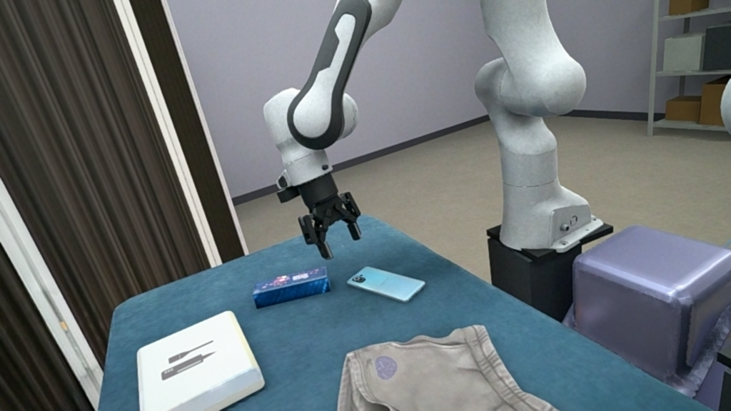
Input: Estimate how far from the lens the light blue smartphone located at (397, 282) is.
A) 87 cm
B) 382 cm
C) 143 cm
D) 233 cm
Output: A) 87 cm
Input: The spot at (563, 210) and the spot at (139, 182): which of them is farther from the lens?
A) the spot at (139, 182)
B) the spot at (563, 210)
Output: A) the spot at (139, 182)
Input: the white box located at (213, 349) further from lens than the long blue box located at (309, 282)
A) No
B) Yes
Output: A) No
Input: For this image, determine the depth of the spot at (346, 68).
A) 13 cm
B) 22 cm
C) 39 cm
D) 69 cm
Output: D) 69 cm
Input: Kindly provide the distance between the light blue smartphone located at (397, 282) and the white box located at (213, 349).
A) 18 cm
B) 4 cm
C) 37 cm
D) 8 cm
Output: C) 37 cm
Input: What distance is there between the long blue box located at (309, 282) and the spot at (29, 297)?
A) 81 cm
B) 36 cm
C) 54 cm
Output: A) 81 cm
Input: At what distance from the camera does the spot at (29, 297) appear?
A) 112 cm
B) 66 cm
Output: A) 112 cm
